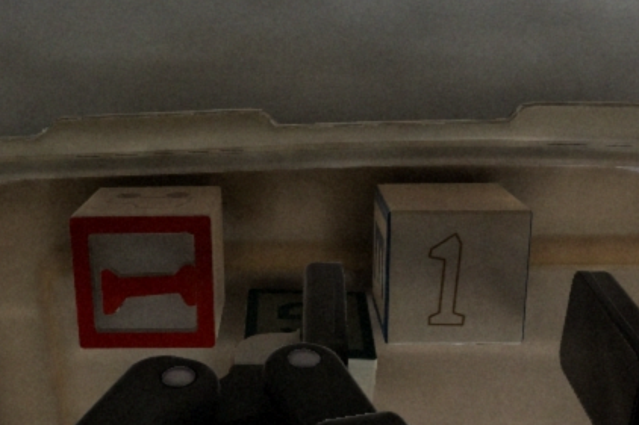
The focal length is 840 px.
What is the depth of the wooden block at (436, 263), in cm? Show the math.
True size ~ 3.6 cm
Edges: (372, 263), (528, 263)
Size in the image = 528 - 372 = 156 px
Distance = focal length * true size / size in the image = 840 * 3.6 / 156 = 19.4 cm
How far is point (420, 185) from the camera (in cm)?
20.0
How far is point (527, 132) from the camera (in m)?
0.152
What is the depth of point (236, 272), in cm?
21.0
